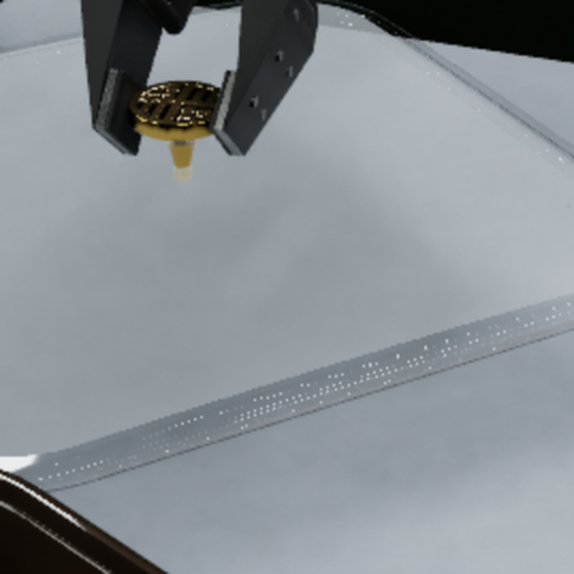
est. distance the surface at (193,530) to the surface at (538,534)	3.9 inches
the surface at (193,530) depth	17.3 inches
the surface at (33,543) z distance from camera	13.2 inches
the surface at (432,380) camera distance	19.7 inches
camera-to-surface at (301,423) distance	19.0 inches
